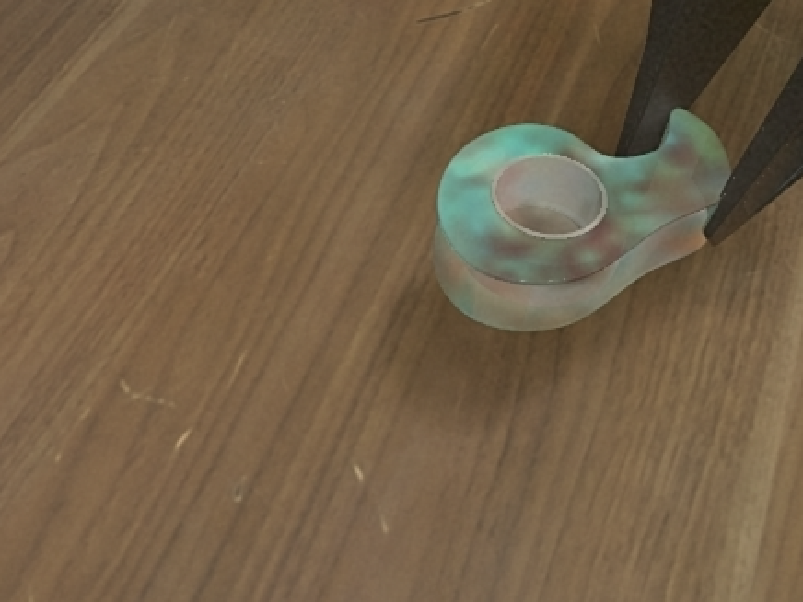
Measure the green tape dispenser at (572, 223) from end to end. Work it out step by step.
True size ≈ 7.2 cm
Edge pixels: (432, 237), (716, 209)
Size in pixels = √((716 − 432)² + (237 − 209)²) = 285 px
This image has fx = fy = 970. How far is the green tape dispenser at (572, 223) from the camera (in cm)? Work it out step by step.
Distance from the camera = focal length × true size ÷ size in pixels = 970 × 7.2 ÷ 285 = 24.5 cm
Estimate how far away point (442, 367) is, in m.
0.311
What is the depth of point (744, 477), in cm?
29.7
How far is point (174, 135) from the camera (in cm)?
36.0
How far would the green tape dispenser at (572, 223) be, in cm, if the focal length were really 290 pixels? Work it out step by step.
Distance from the camera = focal length × true size ÷ size in pixels = 290 × 7.2 ÷ 285 = 7.3 cm
